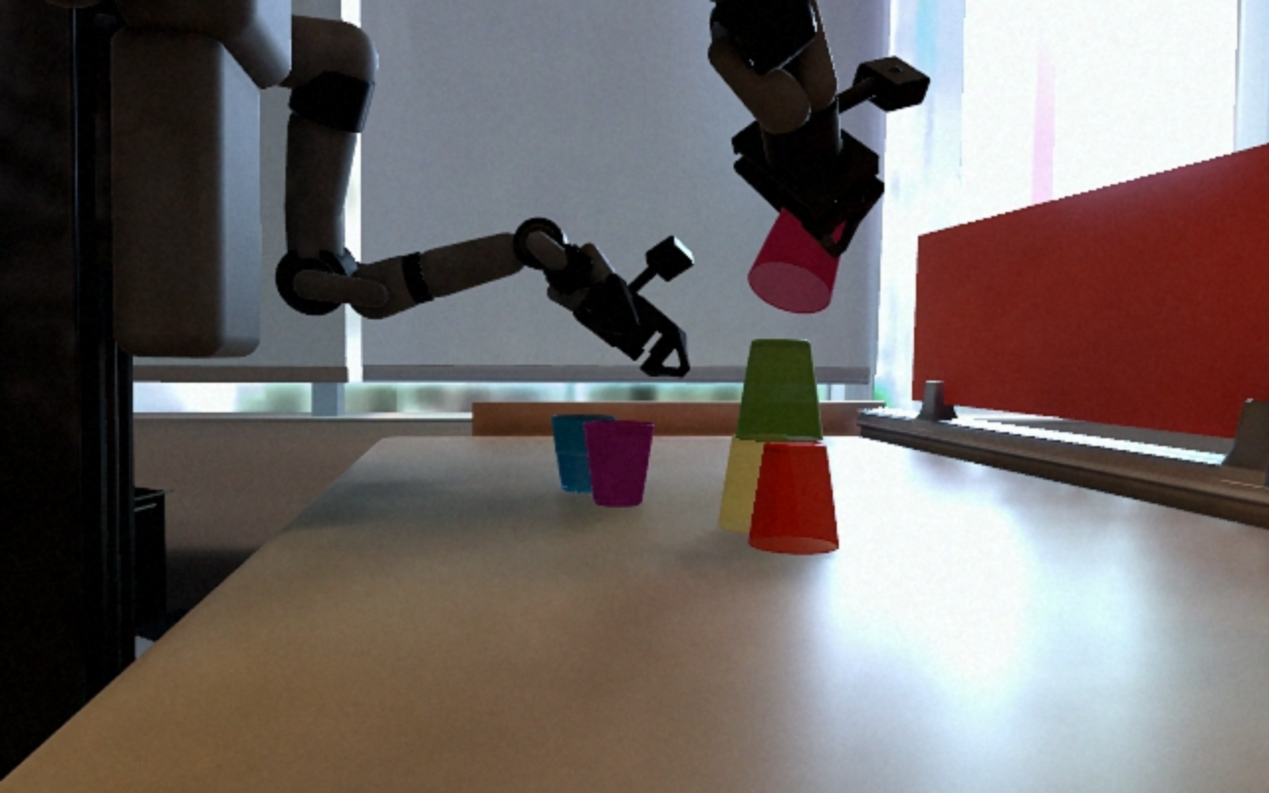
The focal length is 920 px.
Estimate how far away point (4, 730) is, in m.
0.82
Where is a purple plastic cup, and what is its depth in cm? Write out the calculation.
Pixel: (621, 441)
Edges: (589, 463), (648, 463)
Size in the image = 648 - 589 = 59 px
Actual size ≈ 6.2 cm
Depth = focal length · actual size / size in the image = 920 · 6.2 / 59 = 96.7 cm
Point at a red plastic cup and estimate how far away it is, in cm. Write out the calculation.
Pixel: (788, 484)
Edges: (793, 442), (793, 554)
Size in the image = 554 - 442 = 112 px
Actual size ≈ 9.1 cm
Depth = focal length · actual size / size in the image = 920 · 9.1 / 112 = 74.8 cm
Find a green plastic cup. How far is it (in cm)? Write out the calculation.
Pixel: (774, 369)
Edges: (779, 339), (779, 442)
Size in the image = 442 - 339 = 103 px
Actual size ≈ 8.8 cm
Depth = focal length · actual size / size in the image = 920 · 8.8 / 103 = 78.6 cm
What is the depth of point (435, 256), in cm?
113.6
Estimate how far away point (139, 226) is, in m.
0.79
